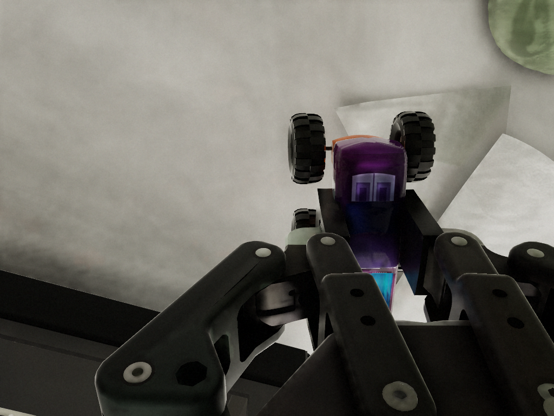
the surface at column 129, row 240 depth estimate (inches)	9.8
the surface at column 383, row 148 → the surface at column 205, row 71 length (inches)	3.8
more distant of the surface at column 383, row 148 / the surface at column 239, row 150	surface at column 239, row 150
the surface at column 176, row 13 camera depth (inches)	7.7
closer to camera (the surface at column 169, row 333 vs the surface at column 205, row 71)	surface at column 169, row 333
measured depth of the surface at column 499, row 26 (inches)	7.3
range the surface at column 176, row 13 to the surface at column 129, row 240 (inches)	4.7
